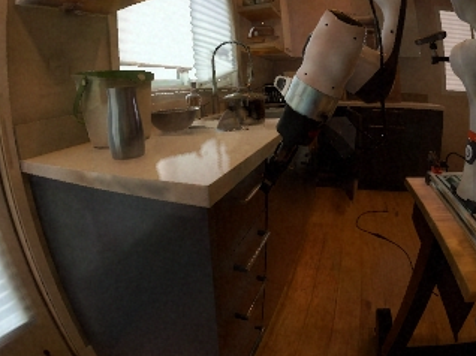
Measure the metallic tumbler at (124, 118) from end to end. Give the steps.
Real size ≈ 15.9 cm
Edge pixels: (123, 86), (127, 159)
Size in the image = √((127 - 123)² + (159 - 86)²) = 73 px
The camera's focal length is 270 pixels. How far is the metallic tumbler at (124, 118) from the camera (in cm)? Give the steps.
Distance from the camera = focal length · real size / size in the image = 270 · 15.9 / 73 = 58.8 cm
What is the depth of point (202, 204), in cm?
39.9
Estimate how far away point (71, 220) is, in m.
0.641
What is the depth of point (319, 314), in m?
1.089
